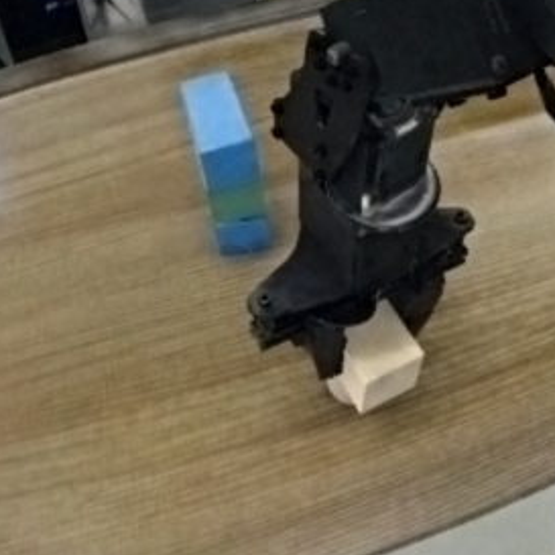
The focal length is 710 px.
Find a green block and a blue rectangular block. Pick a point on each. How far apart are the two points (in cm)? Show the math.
Green block: pixel (236, 202), depth: about 38.0 cm
Blue rectangular block: pixel (212, 114), depth: about 35.5 cm
Offset in the image plane: about 4.4 cm
Depth offset = 38.0 - 35.5 = 2.5 cm
Straight-line distance = sqrt(offset in the image plane^2 + depth offset^2) = sqrt(4.4^2 + 2.5^2) = 5.1 cm
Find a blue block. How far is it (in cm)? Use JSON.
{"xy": [244, 232], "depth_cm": 39.8}
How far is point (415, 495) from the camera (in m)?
0.321
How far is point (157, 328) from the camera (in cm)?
38.8
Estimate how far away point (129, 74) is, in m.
0.528
